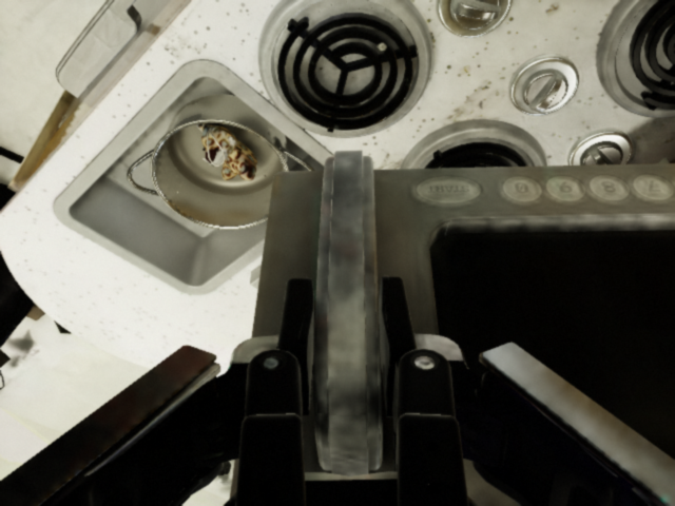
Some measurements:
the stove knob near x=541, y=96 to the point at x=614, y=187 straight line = 11 in
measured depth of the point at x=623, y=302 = 8 in
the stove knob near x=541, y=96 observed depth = 20 in
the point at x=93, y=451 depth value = 5 in
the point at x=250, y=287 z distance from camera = 27 in
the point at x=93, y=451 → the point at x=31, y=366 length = 77 in
